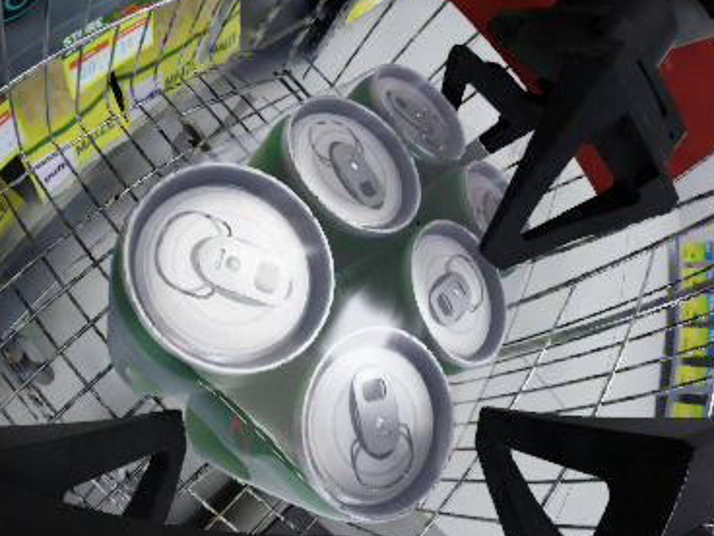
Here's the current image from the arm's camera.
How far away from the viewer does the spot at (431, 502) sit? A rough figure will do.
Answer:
81cm
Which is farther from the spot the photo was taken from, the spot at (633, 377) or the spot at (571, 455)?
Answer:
the spot at (633, 377)
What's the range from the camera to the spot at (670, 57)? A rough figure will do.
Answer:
18cm
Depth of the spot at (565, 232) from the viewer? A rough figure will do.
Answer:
13cm
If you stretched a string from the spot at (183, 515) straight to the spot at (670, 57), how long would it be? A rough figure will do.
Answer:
87cm
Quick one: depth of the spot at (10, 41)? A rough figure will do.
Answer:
17cm
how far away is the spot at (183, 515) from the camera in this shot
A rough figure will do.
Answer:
56cm
